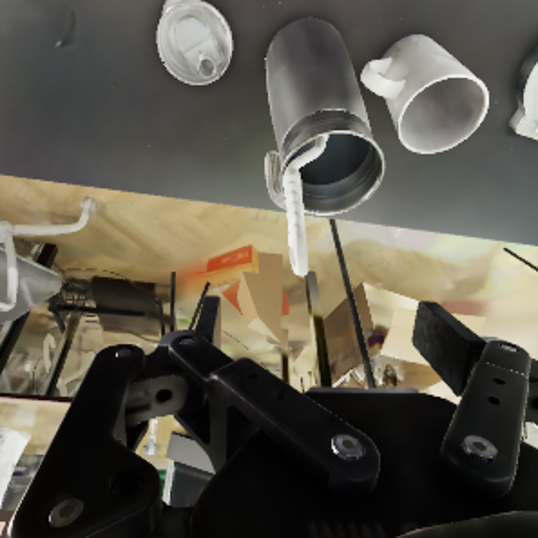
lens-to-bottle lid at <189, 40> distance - 41 cm
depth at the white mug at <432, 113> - 42 cm
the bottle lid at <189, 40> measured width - 9 cm
